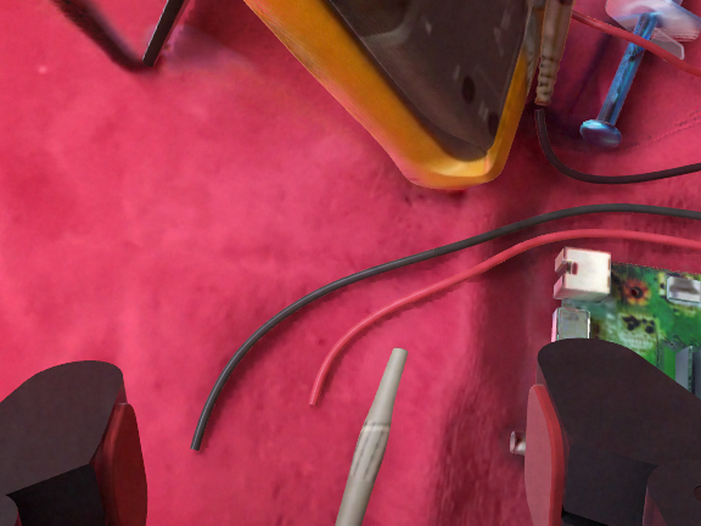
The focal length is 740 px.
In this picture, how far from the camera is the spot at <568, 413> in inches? 6
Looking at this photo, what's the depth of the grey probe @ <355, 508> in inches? 9
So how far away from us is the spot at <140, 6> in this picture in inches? 12
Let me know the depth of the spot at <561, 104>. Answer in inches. 11
